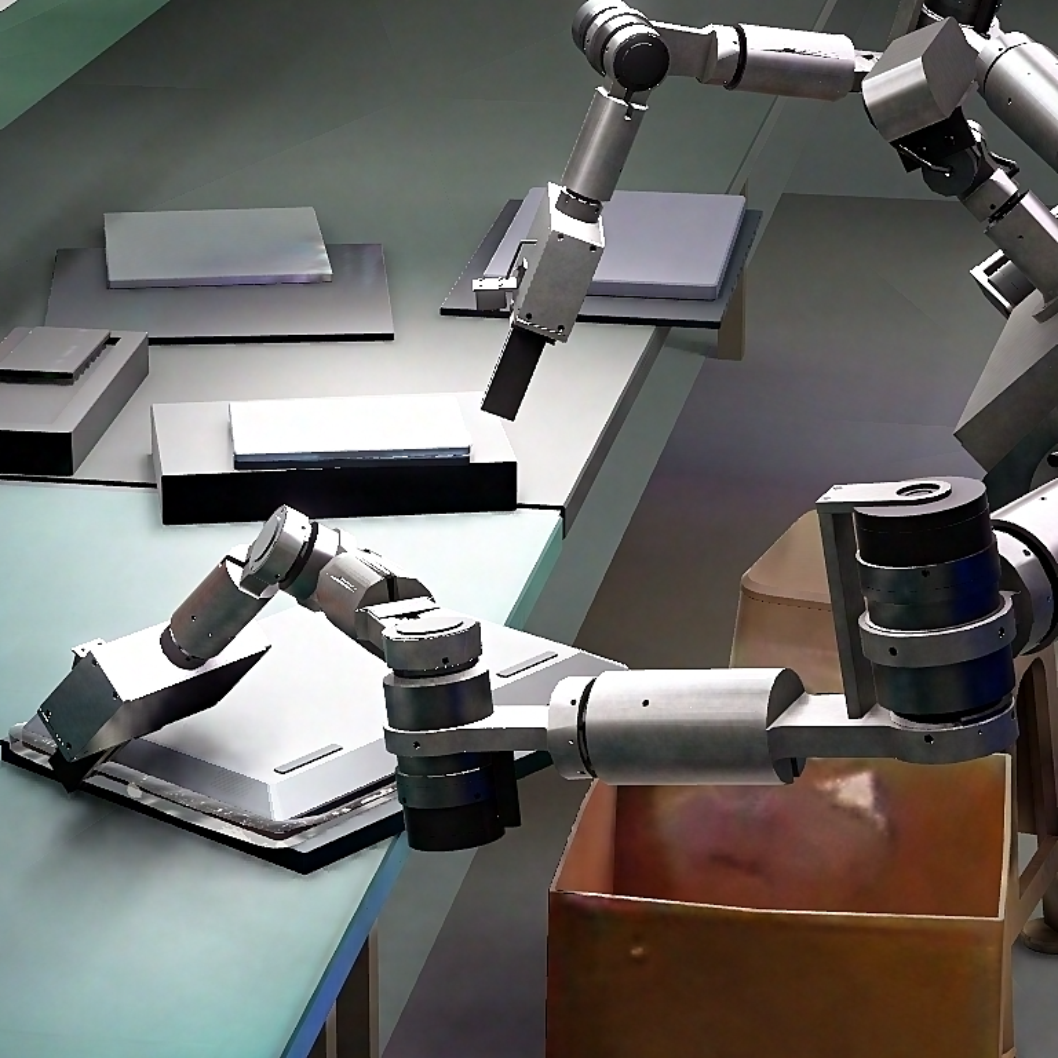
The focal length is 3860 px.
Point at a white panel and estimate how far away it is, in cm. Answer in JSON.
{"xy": [442, 430], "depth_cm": 334.0}
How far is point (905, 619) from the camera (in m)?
2.11
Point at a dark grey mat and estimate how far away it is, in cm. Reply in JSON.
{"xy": [181, 312], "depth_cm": 387.4}
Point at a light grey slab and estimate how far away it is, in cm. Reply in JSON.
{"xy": [303, 258], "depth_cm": 402.8}
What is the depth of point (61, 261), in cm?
405.3
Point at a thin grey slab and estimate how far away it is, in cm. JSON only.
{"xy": [72, 346], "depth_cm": 363.3}
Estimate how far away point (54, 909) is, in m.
2.57
